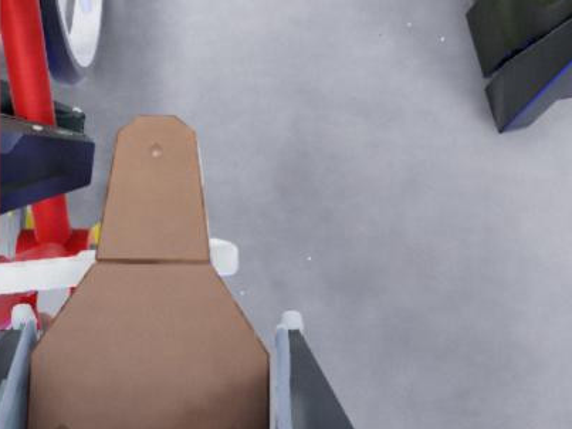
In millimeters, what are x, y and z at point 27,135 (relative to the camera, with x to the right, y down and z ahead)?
(-56, -17, 186)

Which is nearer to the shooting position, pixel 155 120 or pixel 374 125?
pixel 155 120

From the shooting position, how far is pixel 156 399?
0.092 meters

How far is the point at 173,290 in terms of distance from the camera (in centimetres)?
9.4

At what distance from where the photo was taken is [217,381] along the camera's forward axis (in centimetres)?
9.2

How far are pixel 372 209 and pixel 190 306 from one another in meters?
0.178

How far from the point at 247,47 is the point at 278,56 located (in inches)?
0.41

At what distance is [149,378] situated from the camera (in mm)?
92

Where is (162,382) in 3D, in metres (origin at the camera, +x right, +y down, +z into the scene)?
(-0.013, 0.018, 0.092)

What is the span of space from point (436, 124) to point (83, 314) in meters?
0.198

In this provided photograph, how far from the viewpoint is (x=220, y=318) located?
0.094 m

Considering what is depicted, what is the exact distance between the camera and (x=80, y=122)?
8.11 inches

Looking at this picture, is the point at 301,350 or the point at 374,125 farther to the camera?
the point at 374,125

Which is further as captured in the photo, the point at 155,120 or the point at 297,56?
the point at 297,56

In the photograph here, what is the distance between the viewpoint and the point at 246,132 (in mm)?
270

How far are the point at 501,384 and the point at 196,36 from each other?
142 mm

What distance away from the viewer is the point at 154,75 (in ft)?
0.894
